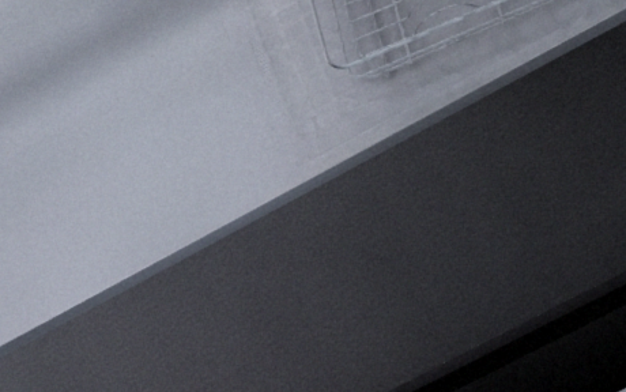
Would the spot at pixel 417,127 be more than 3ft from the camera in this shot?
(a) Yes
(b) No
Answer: (a) Yes
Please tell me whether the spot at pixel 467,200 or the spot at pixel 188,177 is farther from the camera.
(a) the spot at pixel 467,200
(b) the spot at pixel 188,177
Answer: (a) the spot at pixel 467,200
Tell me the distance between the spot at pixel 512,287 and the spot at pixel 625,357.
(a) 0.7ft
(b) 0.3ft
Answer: (a) 0.7ft
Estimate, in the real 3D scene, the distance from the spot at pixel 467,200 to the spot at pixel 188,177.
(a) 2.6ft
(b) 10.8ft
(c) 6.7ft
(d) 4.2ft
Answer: (a) 2.6ft
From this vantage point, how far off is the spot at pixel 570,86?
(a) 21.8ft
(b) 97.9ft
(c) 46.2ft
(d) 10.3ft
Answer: (d) 10.3ft
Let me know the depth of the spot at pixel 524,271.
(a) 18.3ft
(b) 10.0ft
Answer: (b) 10.0ft
